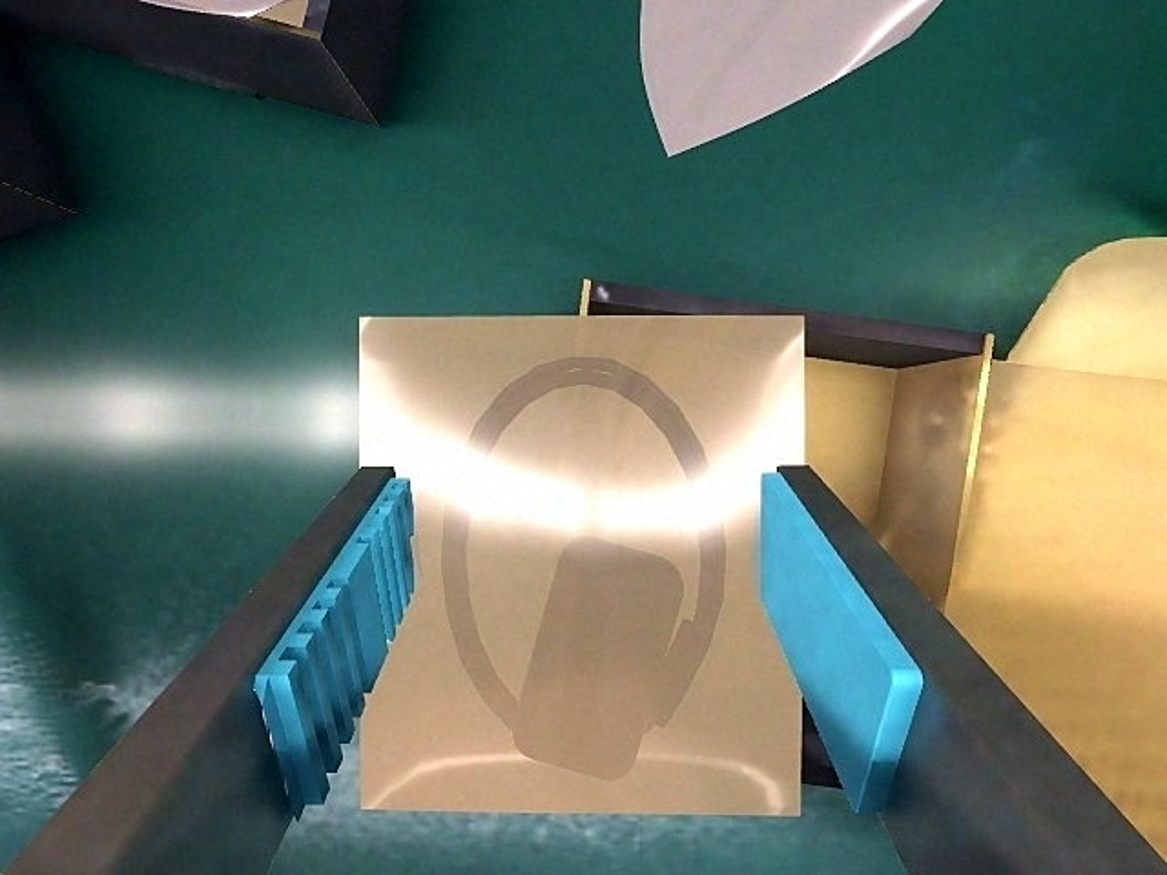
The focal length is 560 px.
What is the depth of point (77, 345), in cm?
15.7
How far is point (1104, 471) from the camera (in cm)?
11.4
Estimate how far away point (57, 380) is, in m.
0.16
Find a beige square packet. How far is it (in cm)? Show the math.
Position in the image: (538, 507)
Endpoints: (581, 315), (581, 812)
Apparent size = 812 - 315 = 497 px
Physical size ≈ 9.0 cm
Depth = focal length · physical size / apparent size = 560 · 9.0 / 497 = 10.1 cm
